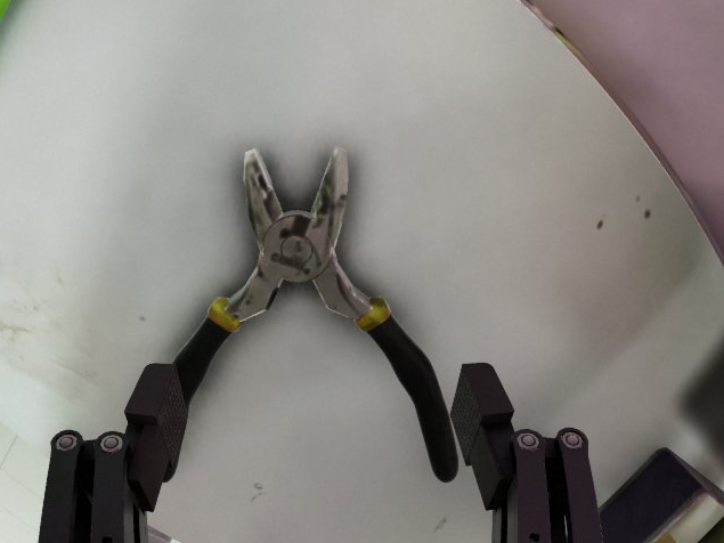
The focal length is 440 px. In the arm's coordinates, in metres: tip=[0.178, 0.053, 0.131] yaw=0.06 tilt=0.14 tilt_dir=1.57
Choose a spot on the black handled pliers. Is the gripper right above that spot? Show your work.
Black handled pliers: pixel (298, 245)
Where the gripper would land: (316, 302)
Offset right in the picture ≈ -0.006 m
Offset up in the picture ≈ 0.025 m
Picture right, in the arm's axes = (cos(yaw), sin(yaw)) = (cos(0.06), sin(0.06)) = (0.998, 0.060)
Picture up, in the arm's axes = (-sin(yaw), cos(yaw)) = (-0.060, 0.998)
Move = offset right × picture right + offset up × picture up = -0.006 × (0.998, 0.060) + 0.025 × (-0.060, 0.998) = (-0.007, 0.025) m
Target = tip + move = (0.178, 0.053) + (-0.007, 0.025) = (0.171, 0.078) m
Distance to move = √((-0.007)² + 0.025²) = 0.026 m
Lined up (within 0.02 m)? 0.026 ≥ 0.02, so no
